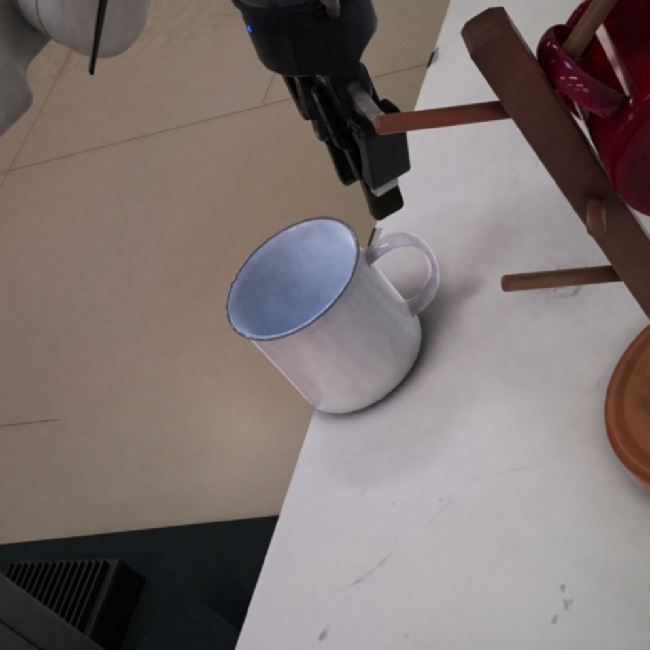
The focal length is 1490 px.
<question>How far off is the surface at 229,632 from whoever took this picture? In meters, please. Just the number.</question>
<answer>1.41</answer>
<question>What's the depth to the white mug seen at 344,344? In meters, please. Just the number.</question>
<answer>1.00</answer>
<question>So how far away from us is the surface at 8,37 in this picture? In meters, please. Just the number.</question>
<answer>1.15</answer>
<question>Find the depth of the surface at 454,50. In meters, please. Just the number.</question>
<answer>1.26</answer>
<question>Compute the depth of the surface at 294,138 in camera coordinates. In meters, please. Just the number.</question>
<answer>2.32</answer>
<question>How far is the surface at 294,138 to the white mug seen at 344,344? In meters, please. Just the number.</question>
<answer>1.35</answer>
